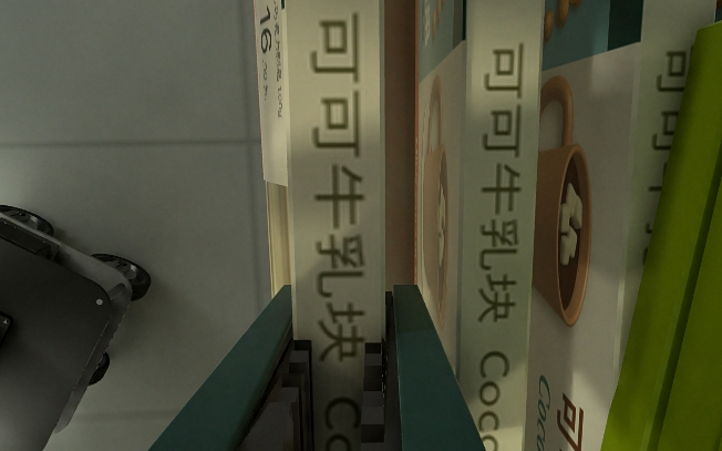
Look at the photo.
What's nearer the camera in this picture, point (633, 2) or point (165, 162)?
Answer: Point (633, 2).
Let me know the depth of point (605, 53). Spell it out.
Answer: Eight centimetres.
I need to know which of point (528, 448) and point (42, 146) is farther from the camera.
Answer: Point (42, 146).
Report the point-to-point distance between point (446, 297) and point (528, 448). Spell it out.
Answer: Six centimetres.
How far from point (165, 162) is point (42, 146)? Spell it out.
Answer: Thirty-two centimetres.
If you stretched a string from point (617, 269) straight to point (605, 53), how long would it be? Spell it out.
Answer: Three centimetres.
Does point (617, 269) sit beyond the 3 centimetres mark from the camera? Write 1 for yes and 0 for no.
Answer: 1
